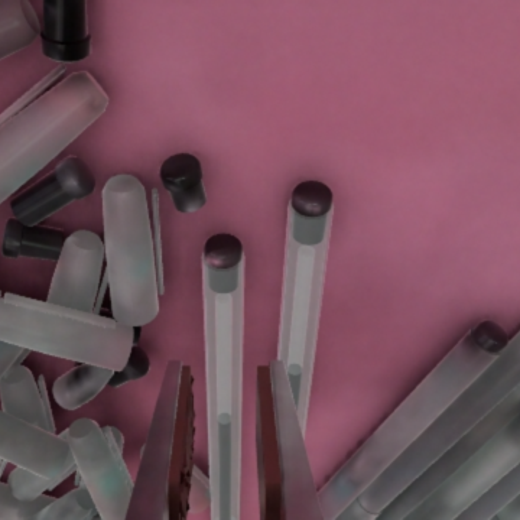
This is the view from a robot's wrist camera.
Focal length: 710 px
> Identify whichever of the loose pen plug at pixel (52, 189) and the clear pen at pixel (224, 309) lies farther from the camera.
The clear pen, by depth.
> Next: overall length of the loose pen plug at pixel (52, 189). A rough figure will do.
Looks like 2cm.
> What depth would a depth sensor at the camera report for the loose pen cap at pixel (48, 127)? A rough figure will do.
It's 13cm away.
